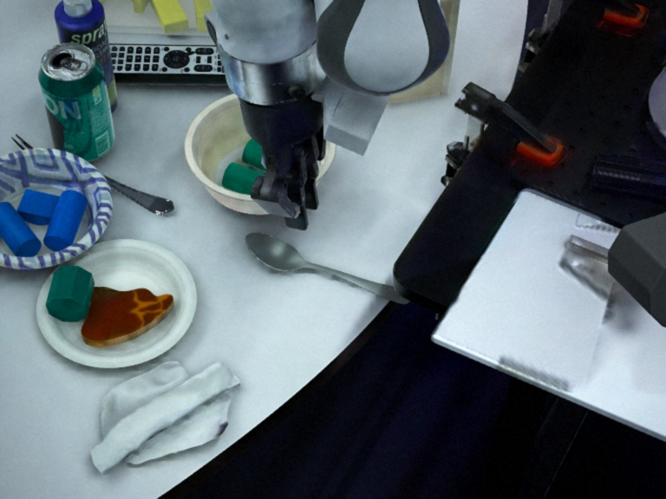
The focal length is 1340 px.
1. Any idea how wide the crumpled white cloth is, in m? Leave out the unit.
0.13
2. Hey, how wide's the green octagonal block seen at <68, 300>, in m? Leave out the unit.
0.04
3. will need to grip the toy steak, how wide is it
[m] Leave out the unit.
0.07
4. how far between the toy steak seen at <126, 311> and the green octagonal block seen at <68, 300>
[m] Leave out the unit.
0.06
